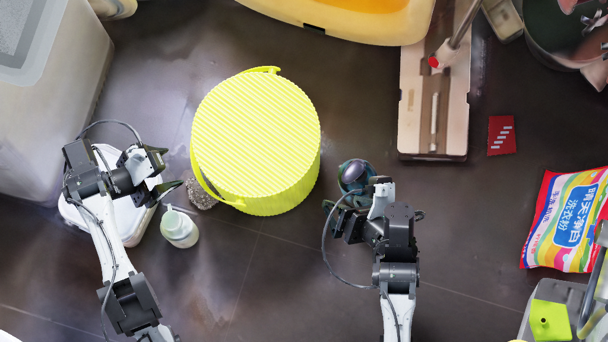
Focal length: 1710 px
Q1. Can you measure the small red packet located at <499, 141> to the yellow bucket located at <293, 197>? Report lengths in centimetres. No need to be exact.
A1. 47 centimetres

Q2. Need depth of the small red packet located at <499, 141> from the camera. Report lengths in centimetres. No need to be exact.
A2. 361 centimetres

Q3. I'd like the distance from the camera to pixel <504, 135>. Report lengths in centimetres. No need to be exact.
A3. 361 centimetres

Q4. Tell me how far into the scene the yellow bucket located at <293, 197> sits, measured from the camera. Report lengths in centimetres. No need to be exact.
A4. 347 centimetres

Q5. How far is pixel <100, 28> to pixel <569, 309>? Report lengths in centimetres. No need to be exact.
A5. 111 centimetres

Q6. What's the depth to pixel <580, 175>? Report lengths in centimetres. No need to be exact.
A6. 348 centimetres

